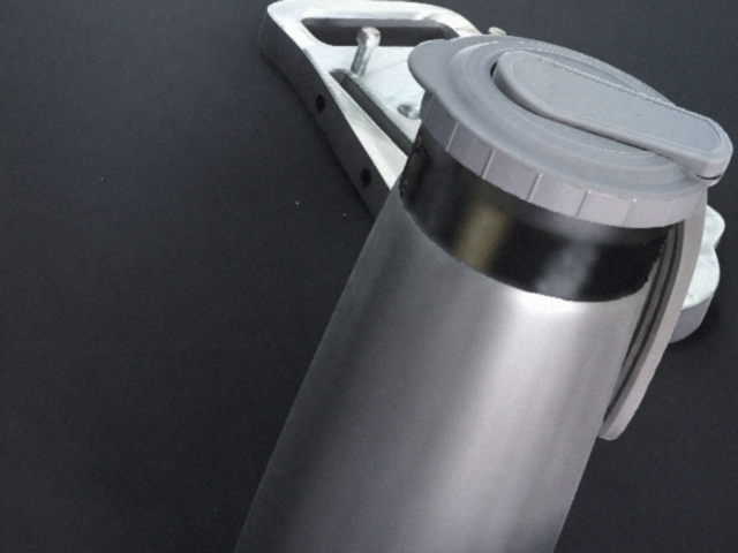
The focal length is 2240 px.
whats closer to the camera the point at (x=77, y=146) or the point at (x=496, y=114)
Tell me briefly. That would be the point at (x=496, y=114).
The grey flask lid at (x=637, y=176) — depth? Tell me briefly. Roughly 0.608m from the viewpoint.
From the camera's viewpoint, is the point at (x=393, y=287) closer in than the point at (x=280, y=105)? yes
